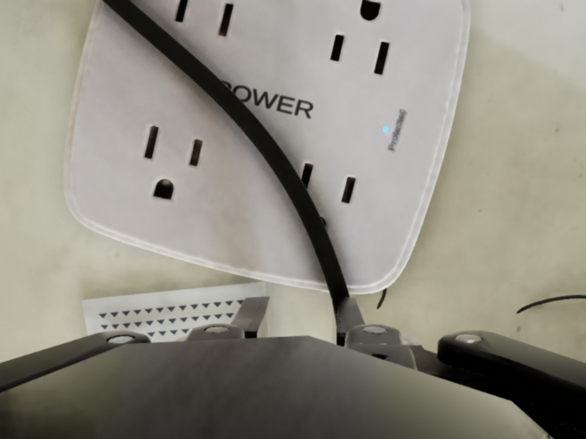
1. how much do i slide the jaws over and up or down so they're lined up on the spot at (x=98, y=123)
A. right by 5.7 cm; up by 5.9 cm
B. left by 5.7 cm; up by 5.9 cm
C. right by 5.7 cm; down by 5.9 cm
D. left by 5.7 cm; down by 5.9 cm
B.
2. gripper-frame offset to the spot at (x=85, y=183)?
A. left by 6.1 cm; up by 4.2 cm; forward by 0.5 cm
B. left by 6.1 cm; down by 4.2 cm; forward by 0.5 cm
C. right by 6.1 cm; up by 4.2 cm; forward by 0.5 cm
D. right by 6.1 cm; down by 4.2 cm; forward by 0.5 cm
A.
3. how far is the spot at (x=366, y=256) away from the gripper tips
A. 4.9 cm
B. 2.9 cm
B.
